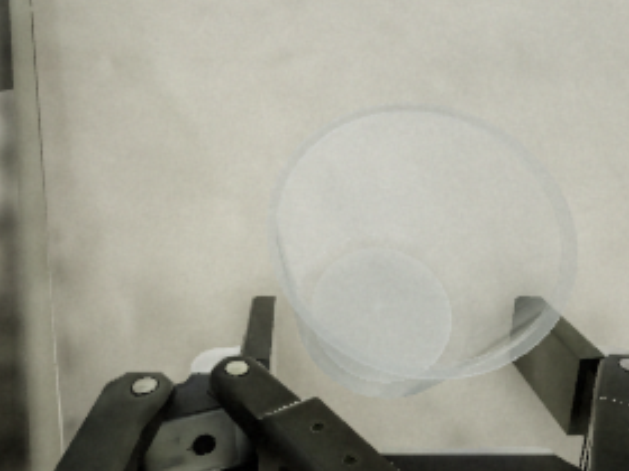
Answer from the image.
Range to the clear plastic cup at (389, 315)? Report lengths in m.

0.178 metres

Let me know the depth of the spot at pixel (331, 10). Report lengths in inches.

9.5 inches

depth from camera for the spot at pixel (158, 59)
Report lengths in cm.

22.6 centimetres

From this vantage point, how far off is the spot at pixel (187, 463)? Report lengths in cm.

11.2 centimetres

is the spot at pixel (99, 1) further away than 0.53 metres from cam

nope

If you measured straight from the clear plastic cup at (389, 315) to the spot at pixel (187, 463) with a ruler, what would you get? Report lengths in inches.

3.4 inches

